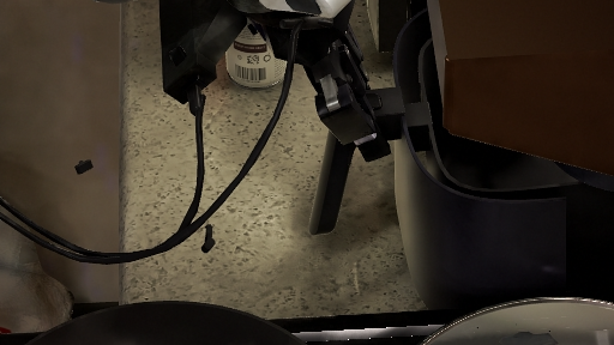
The distance from the camera to the point at column 293, row 103 is 2.06 metres.
Measured from the camera, the point at column 179, row 139 is 2.03 metres away.
The camera sees the point at column 2, row 242 at a depth of 2.85 metres.
The z-distance from the camera to the point at column 477, row 204 is 1.73 metres.
The estimated distance from the point at column 2, row 242 to the point at column 266, row 324 is 1.22 metres.
